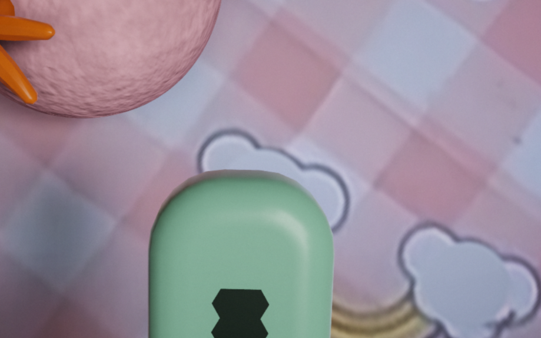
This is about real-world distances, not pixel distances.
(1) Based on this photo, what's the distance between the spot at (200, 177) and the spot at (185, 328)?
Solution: 2.0 centimetres.
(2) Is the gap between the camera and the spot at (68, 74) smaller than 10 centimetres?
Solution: No.
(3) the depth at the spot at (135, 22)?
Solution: 16.9 centimetres.
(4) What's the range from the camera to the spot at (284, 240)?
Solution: 10.2 centimetres.
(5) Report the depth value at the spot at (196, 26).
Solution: 18.0 centimetres.
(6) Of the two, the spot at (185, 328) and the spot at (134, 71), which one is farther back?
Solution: The spot at (134, 71).
